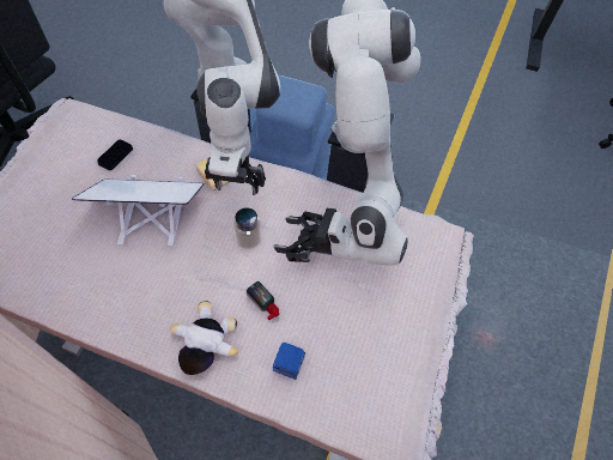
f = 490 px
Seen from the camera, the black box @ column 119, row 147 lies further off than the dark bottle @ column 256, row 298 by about 1 foot.
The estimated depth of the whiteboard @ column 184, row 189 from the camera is 5 feet.
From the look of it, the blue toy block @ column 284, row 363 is 4 feet from the camera.
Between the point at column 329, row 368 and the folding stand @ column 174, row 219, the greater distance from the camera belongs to the folding stand @ column 174, row 219.
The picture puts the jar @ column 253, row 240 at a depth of 4 feet.
